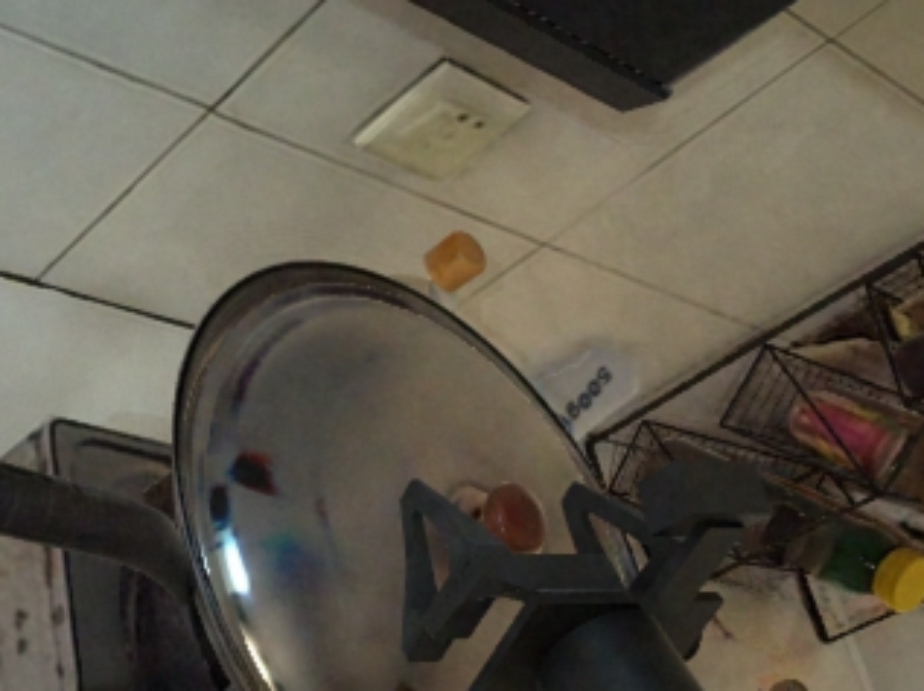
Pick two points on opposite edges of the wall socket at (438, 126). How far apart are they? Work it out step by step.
True span ~ 8.7 cm
Edge pixels: (396, 166), (489, 79)
Span in the image = sqrt((489 - 396)**2 + (166 - 79)**2) = 127 px
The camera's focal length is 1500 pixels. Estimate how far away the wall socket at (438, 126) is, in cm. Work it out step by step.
Distance from the camera = focal length * true span / span in the image = 1500 * 8.7 / 127 = 102.8 cm
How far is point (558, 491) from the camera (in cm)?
85.4
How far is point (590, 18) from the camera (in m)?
0.80
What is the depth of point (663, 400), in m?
1.39
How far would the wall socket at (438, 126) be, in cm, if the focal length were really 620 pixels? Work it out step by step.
Distance from the camera = focal length * true span / span in the image = 620 * 8.7 / 127 = 42.5 cm
